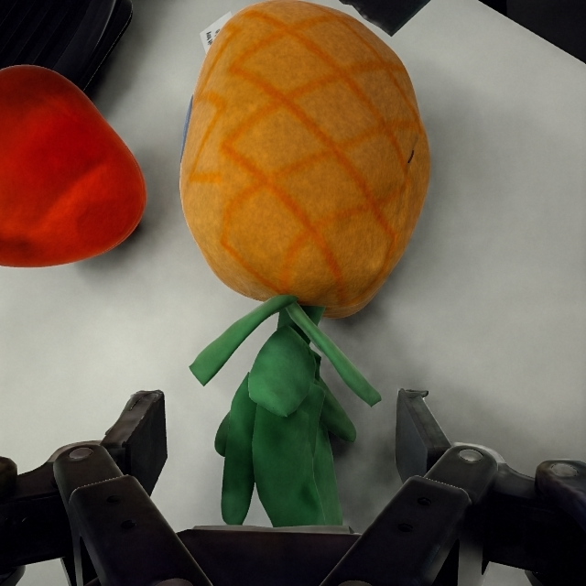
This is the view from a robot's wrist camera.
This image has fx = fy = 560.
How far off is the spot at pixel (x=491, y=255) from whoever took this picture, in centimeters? 19.5 cm.
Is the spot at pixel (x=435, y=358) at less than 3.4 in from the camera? Nope.
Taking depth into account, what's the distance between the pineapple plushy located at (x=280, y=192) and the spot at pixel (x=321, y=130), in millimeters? 21 mm.
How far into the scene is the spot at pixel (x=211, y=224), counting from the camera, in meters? 0.163 m.
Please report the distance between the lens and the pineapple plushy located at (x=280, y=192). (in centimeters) 14.9 cm.
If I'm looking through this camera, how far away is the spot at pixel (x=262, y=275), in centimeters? 15.8 cm.
